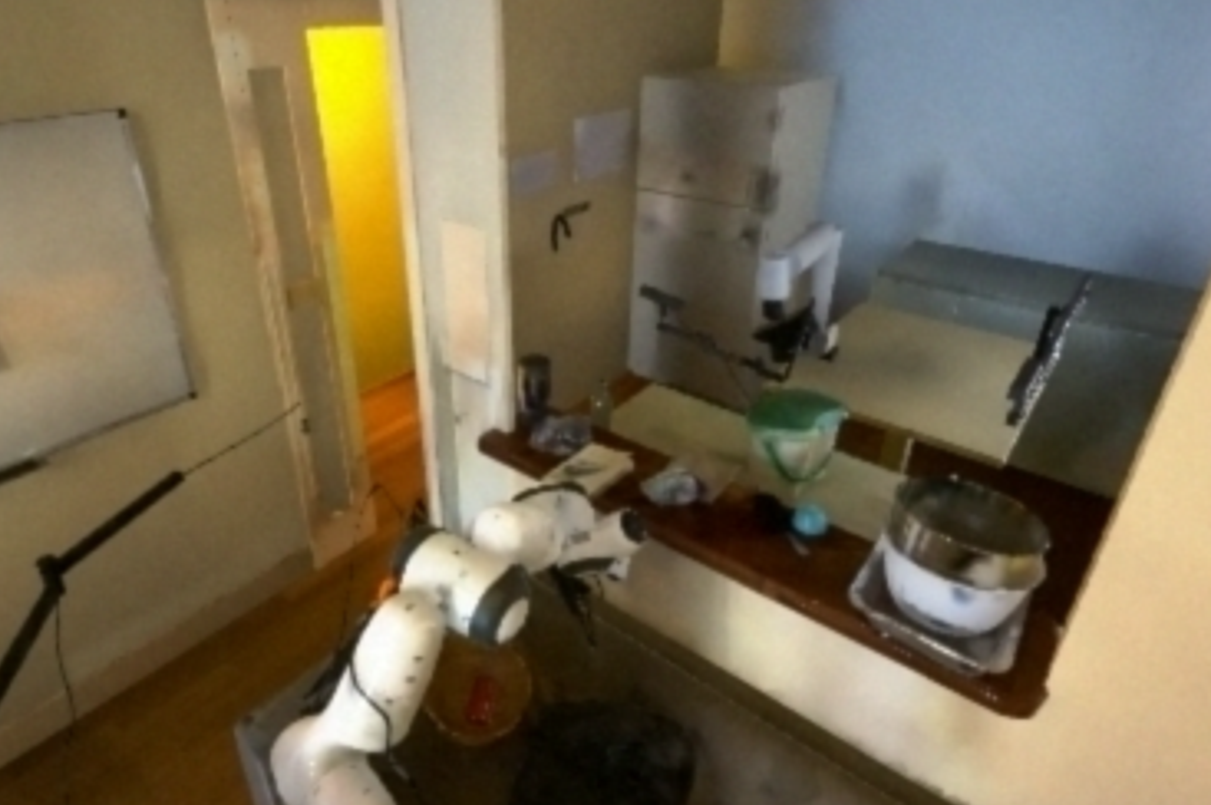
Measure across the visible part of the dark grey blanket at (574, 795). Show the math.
Physical size: about 39.7 cm
Endpoints: (508, 791), (689, 802)
Size in pixels = sqrt((689 - 508)^2 + (802 - 791)^2) = 181 px
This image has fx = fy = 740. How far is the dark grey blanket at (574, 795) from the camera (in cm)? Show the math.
Distance from the camera = focal length * physical size / size in pixels = 740 * 39.7 / 181 = 162.3 cm
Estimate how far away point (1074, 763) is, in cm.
126.4
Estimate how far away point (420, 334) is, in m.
2.05
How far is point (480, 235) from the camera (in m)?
1.77
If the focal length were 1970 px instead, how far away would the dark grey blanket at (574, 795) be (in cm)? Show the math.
Distance from the camera = focal length * physical size / size in pixels = 1970 * 39.7 / 181 = 432.1 cm
